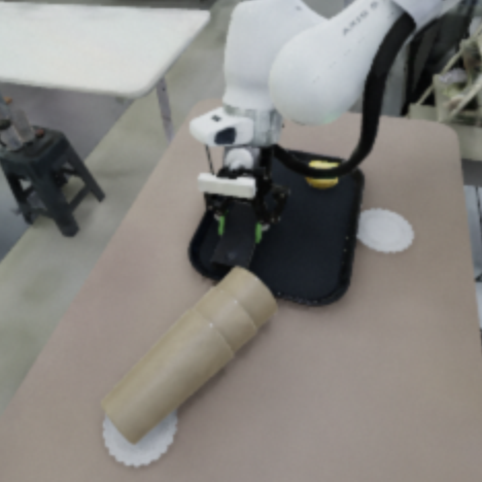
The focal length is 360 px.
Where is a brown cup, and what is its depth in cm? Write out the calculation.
Position in the image: (227, 314)
Edges: (205, 294), (247, 340)
Size in the image = √((247 - 205)² + (340 - 294)²) = 62 px
True size ≈ 8.1 cm
Depth = focal length · true size / size in the image = 360 · 8.1 / 62 = 47.0 cm
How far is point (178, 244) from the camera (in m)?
0.66
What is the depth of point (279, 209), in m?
0.56
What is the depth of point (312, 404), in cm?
47.2
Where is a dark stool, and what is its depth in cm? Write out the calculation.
Position in the image: (46, 182)
Edges: (18, 203), (82, 161)
Size in the image = √((82 - 18)² + (203 - 161)²) = 77 px
True size ≈ 38.6 cm
Depth = focal length · true size / size in the image = 360 · 38.6 / 77 = 180.5 cm
